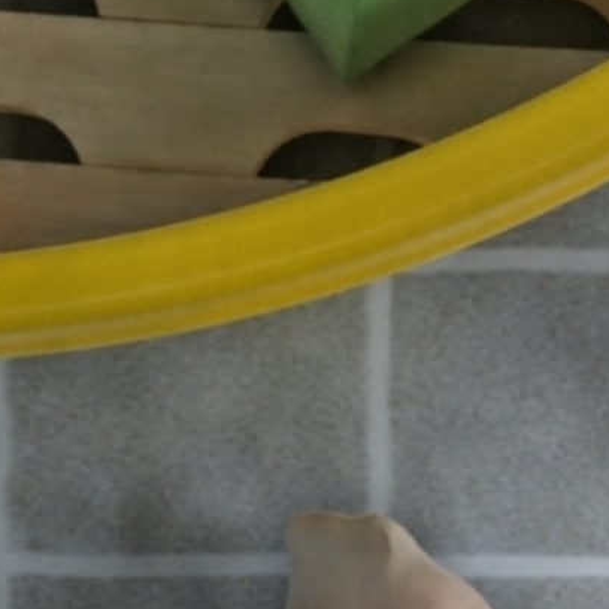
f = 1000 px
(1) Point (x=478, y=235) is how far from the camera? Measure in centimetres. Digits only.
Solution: 7
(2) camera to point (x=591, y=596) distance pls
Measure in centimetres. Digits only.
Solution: 13
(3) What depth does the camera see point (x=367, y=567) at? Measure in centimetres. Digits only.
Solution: 10
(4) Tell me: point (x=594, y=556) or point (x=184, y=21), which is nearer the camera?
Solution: point (x=184, y=21)
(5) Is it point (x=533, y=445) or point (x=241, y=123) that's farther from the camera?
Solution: point (x=533, y=445)
